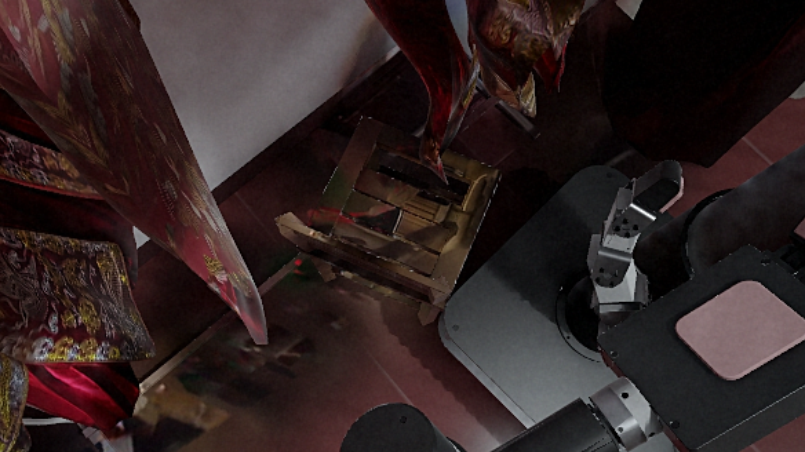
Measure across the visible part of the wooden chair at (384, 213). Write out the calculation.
Physical size ~ 34.9 cm
Edges: (325, 188), (469, 250)
Size in the image = sqrt((469 - 325)**2 + (250 - 188)**2) = 157 px
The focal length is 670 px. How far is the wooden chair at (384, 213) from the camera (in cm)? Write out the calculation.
Depth = focal length * physical size / size in the image = 670 * 34.9 / 157 = 148.9 cm
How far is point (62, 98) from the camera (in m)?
0.56
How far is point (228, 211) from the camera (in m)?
1.92
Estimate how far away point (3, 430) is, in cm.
55.6
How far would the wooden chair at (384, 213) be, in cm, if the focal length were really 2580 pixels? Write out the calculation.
Depth = focal length * physical size / size in the image = 2580 * 34.9 / 157 = 573.5 cm
